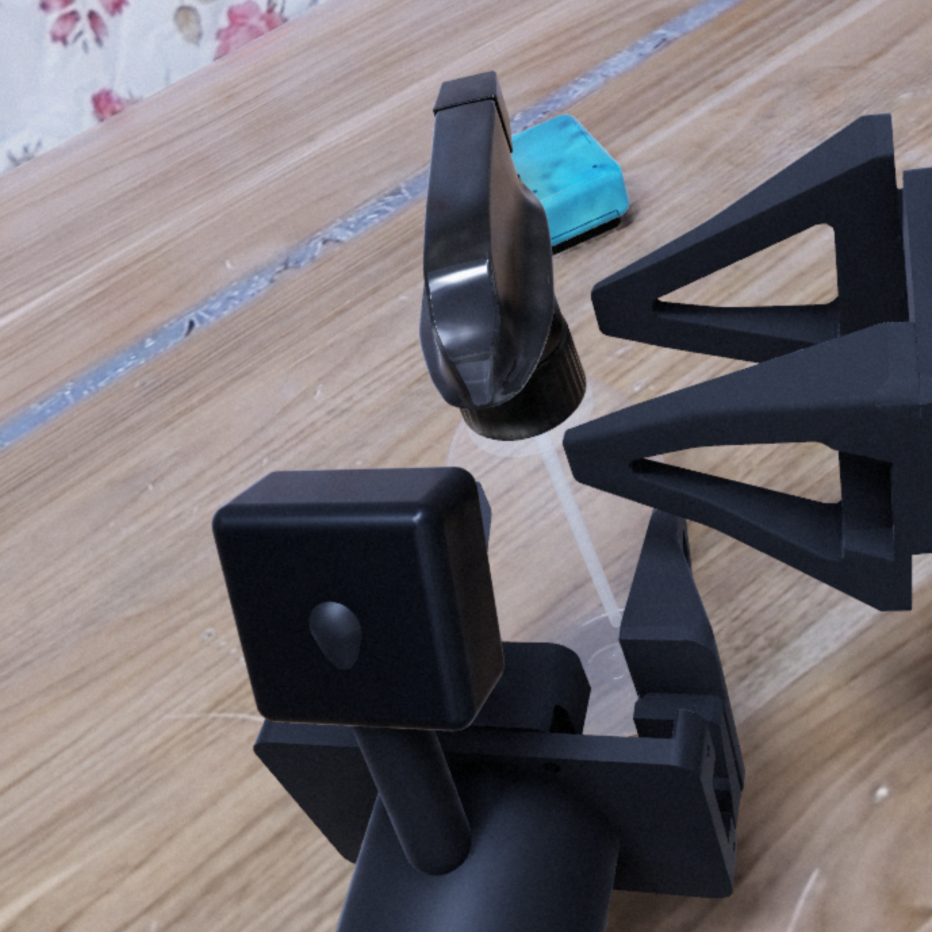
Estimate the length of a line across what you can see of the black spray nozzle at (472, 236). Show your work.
Physical span ≈ 8.4 cm
Edges: (438, 94), (522, 439)
Span in the image = √((522 − 438)² + (439 − 94)²) = 355 px
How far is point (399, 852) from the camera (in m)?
0.233
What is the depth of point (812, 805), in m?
0.328
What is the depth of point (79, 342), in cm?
58.3
